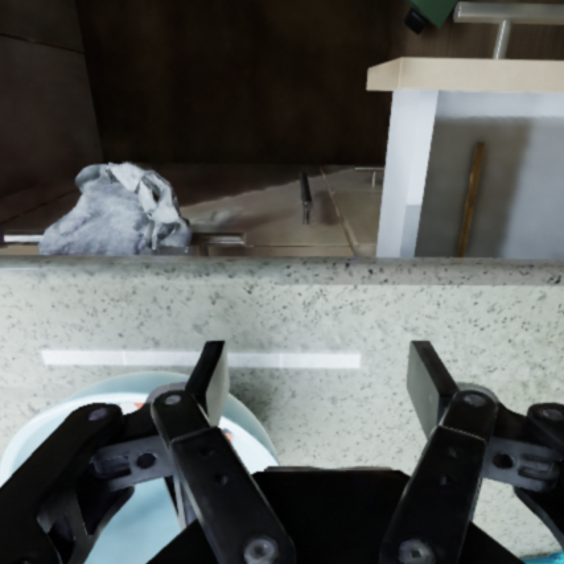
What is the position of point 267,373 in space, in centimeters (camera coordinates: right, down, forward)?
(-1.1, 7.1, 32.0)

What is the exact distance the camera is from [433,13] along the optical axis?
88.2 centimetres

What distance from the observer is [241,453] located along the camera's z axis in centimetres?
33.1

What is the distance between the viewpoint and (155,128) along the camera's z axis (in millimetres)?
1069

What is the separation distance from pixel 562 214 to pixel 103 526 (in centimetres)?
45.1

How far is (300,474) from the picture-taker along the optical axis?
90mm

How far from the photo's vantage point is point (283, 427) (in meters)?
0.341

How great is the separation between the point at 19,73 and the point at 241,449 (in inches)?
27.96

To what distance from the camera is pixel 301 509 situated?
0.266 ft

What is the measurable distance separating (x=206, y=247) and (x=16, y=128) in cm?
52.0

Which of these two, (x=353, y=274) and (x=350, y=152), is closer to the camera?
(x=353, y=274)

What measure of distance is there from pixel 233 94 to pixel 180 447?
1.067 metres

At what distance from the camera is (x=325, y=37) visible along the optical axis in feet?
3.220

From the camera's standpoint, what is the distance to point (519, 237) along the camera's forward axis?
40.6cm

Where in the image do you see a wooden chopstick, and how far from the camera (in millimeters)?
(466, 215), 392 millimeters

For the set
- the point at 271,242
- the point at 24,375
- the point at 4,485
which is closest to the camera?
the point at 4,485

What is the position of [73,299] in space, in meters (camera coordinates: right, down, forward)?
(-0.146, 0.013, 0.298)

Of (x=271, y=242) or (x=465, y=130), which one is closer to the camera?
(x=465, y=130)
